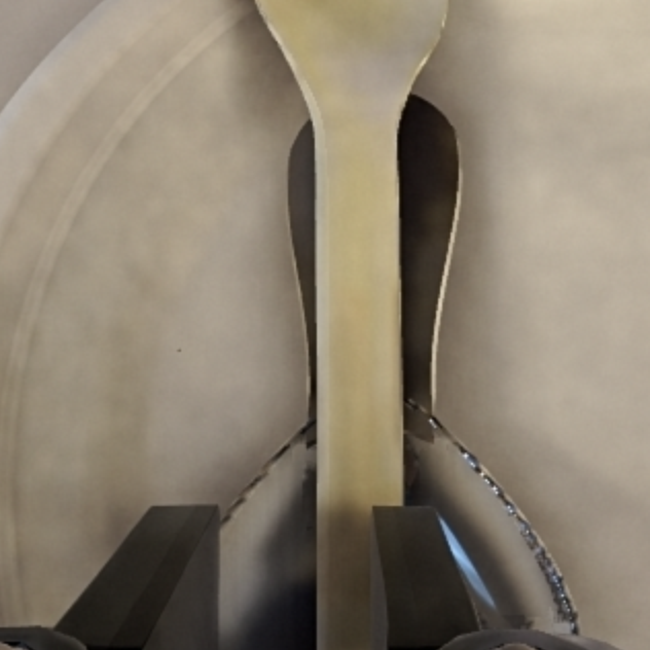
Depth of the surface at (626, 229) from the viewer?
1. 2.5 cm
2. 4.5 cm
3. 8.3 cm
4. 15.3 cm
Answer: 4.
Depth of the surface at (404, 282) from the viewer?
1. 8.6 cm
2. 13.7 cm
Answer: 2.
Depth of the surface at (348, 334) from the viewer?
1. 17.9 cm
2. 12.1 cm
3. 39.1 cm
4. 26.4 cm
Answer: 2.
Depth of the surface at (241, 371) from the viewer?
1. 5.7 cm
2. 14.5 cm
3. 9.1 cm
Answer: 2.
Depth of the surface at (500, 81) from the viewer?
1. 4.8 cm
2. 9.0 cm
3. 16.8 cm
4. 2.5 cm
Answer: 3.
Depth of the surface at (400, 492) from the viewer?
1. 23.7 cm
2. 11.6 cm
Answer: 2.
